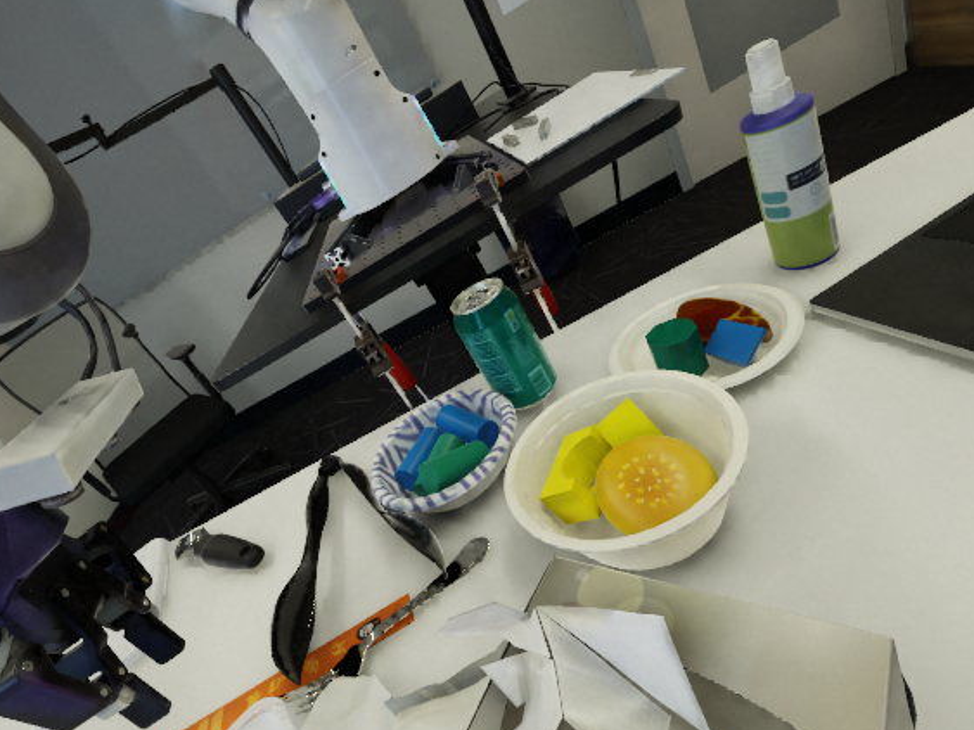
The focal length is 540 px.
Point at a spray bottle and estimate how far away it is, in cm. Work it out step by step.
Pixel: (796, 175)
Opposite edges: (770, 90), (815, 266)
Size in the image = √((815 - 770)² + (266 - 90)²) = 182 px
True size ≈ 15.3 cm
Distance from the camera = focal length · true size / size in the image = 540 · 15.3 / 182 = 45.4 cm
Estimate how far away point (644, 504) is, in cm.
33.1
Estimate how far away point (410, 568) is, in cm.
44.9
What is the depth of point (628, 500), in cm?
33.7
